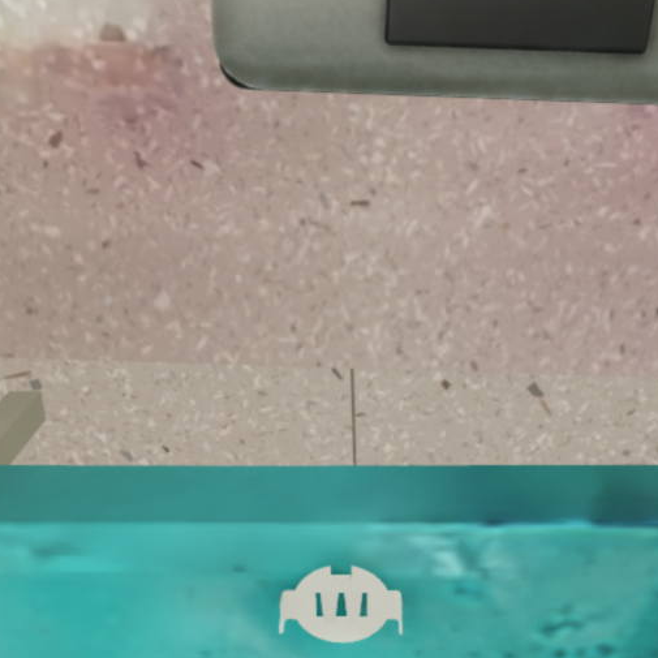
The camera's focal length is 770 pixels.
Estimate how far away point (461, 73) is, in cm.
60.2
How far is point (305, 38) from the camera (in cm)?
58.6
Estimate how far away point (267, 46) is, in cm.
58.9
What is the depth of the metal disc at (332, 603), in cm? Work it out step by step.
Real size ≈ 2.2 cm
Edges: (280, 603), (400, 603)
Size in pixels = 400 − 280 = 120 px
Depth = focal length × real size / size in pixels = 770 × 2.2 / 120 = 14.1 cm
